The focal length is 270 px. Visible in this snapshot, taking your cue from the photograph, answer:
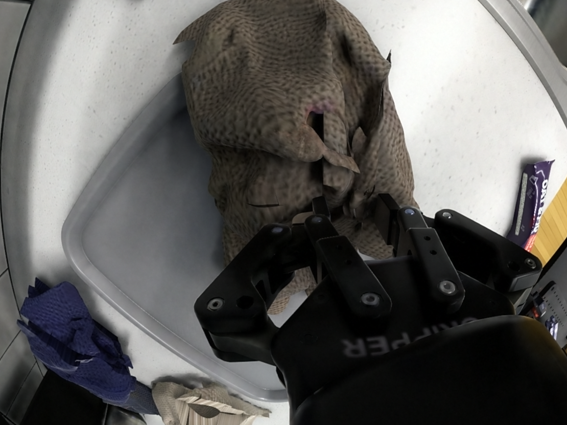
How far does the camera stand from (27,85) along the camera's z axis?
175 millimetres

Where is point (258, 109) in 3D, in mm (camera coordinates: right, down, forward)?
(-12, -49, 123)

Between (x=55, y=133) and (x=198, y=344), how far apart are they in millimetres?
310

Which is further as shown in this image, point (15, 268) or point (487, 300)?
point (15, 268)

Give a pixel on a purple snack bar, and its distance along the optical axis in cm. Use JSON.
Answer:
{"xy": [529, 198], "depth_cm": 20.7}

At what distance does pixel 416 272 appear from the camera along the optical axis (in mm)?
88

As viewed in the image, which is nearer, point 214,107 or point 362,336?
point 362,336

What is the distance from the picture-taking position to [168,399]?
339 mm

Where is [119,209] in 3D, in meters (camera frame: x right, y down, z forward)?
(-0.162, -0.004, 0.236)

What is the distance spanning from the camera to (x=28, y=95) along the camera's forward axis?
180 mm

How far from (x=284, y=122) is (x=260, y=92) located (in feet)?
0.07

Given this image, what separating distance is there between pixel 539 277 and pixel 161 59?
651 mm

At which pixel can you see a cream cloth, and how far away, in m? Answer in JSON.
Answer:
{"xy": [209, 421], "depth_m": 0.339}

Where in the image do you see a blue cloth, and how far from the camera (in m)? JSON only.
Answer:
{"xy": [65, 338], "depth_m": 0.230}

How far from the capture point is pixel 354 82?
0.14 metres

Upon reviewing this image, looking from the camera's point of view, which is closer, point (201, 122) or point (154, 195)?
point (201, 122)

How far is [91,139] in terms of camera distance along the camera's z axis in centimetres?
20.7

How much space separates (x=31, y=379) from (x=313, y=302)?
88.9 centimetres

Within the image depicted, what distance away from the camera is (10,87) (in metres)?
0.17

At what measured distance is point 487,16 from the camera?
14.9cm
